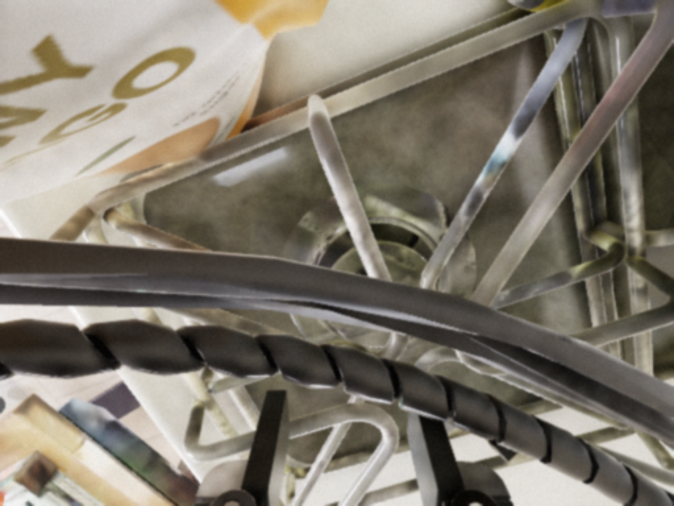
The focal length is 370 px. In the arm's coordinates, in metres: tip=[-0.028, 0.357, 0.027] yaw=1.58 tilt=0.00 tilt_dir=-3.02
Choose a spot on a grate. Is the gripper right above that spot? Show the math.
Grate: pixel (627, 67)
Spot straight below the gripper: (344, 310)
Offset right in the picture ≈ 0.075 m
Offset up in the picture ≈ 0.111 m
Picture right, in the arm's axes = (cos(yaw), sin(yaw)) = (cos(1.58), sin(1.58)) = (-0.009, 1.000)
Picture up, in the arm's axes = (-sin(yaw), cos(yaw)) = (-1.000, -0.009)
Move = offset right × picture right + offset up × picture up = 0.075 × (-0.009, 1.000) + 0.111 × (-1.000, -0.009) = (-0.112, 0.074) m
Target = tip + move = (-0.028, 0.357) + (-0.112, 0.074) = (-0.140, 0.431) m
Distance to move = √((-0.112)² + 0.074²) = 0.134 m
Lined up (within 0.02 m)? 0.134 ≥ 0.02, so no
